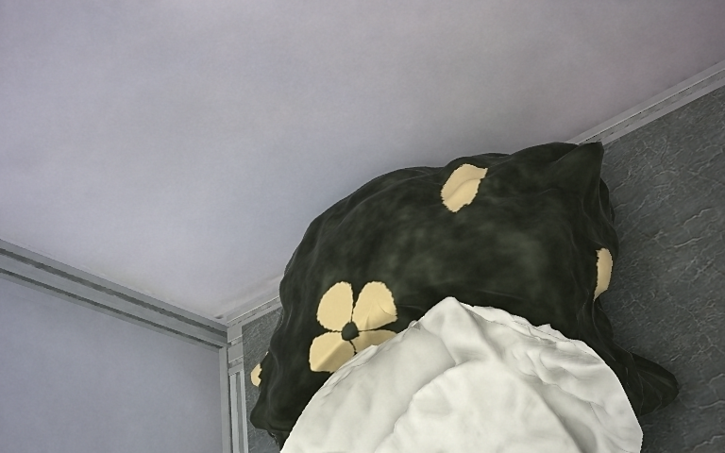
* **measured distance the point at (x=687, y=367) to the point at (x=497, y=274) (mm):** 200
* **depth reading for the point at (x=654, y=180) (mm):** 743
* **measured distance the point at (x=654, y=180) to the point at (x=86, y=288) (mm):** 651
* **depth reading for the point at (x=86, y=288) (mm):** 922
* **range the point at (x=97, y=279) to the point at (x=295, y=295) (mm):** 307
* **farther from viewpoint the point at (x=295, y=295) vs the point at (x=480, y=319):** point at (x=295, y=295)
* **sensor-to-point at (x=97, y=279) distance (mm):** 942
